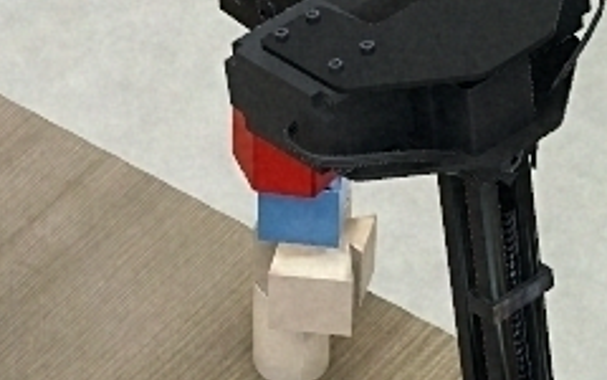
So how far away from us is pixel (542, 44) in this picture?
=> It's roughly 4.1 ft from the lens.
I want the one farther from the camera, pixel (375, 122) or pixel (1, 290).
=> Looks like pixel (1, 290).
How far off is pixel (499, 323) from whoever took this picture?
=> That's 4.2 ft.
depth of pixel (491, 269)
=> Looks like 4.2 ft.
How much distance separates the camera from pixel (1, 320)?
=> About 5.6 ft from the camera.
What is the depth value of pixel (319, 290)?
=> Roughly 5.3 ft.
